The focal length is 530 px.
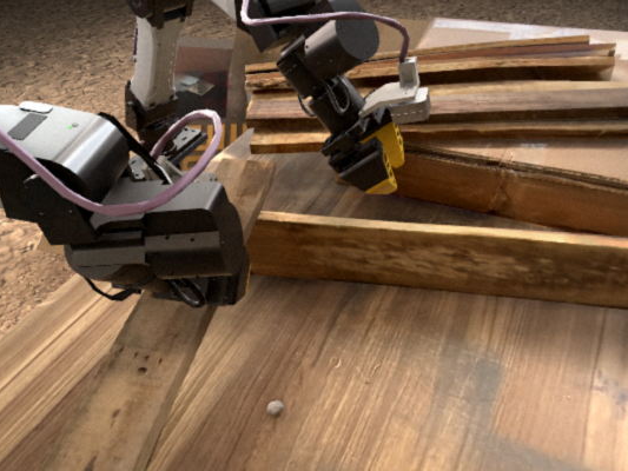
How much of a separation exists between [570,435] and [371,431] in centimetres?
20.8

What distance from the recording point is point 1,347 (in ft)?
2.327

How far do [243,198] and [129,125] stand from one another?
0.459m

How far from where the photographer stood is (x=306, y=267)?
75.0 cm

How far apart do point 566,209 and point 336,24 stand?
473 mm

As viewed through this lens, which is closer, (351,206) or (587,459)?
(587,459)

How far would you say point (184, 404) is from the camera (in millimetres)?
618

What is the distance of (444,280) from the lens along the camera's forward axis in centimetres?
71.0

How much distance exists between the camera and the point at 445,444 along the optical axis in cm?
55.2

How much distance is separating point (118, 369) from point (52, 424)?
0.189m

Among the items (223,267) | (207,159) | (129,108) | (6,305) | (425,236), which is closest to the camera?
(207,159)

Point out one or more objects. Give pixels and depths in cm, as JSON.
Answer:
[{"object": "long wood strip", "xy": [590, 267], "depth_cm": 64.1}, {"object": "wooden strip", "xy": [573, 38], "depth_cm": 99.0}]

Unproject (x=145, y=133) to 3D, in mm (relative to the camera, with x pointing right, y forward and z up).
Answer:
(-315, 1009, 191)

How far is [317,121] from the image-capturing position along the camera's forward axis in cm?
86.4

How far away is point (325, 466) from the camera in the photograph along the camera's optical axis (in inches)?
21.44

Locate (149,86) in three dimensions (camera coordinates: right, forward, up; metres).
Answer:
(-0.277, 0.905, 0.250)

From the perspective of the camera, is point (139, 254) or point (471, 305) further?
point (471, 305)

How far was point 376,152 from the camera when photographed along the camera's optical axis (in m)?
0.603
